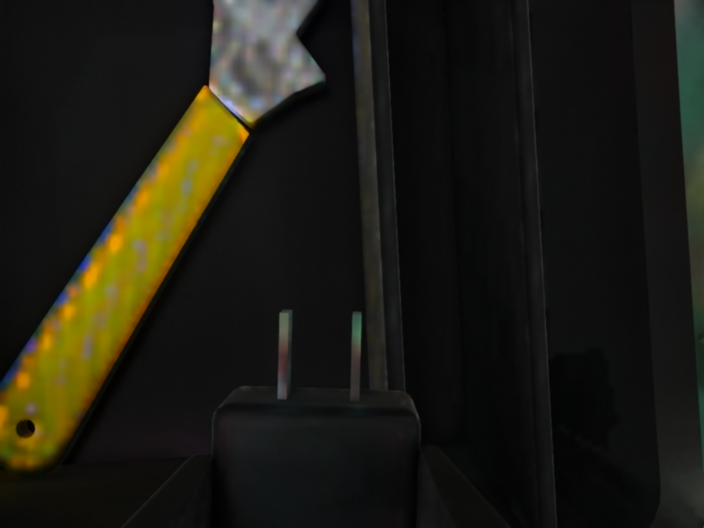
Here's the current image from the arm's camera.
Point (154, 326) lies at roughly 0.236 meters from the camera.
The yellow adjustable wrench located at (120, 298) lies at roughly 0.224 meters from the camera.
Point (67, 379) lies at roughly 0.223 meters from the camera.
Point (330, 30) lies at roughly 0.239 meters from the camera.
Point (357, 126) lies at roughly 0.230 meters from the camera.
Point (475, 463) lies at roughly 0.214 meters from the camera.
